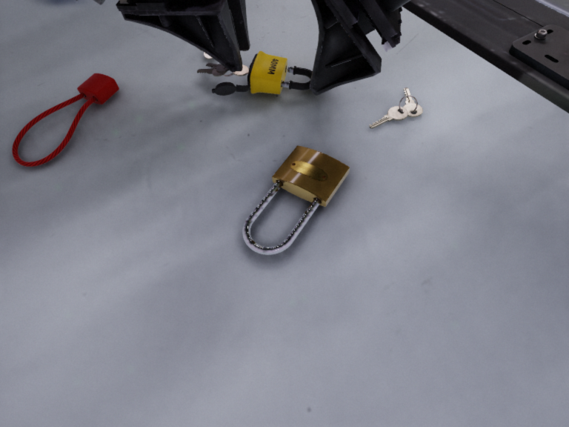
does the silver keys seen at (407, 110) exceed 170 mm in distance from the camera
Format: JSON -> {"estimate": true}
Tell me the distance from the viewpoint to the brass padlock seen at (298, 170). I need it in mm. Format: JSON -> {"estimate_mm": 338}
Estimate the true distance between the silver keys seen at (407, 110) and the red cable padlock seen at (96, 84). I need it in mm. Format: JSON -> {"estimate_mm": 352}
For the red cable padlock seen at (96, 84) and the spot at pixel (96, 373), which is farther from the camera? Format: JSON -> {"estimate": "red cable padlock seen at (96, 84)"}
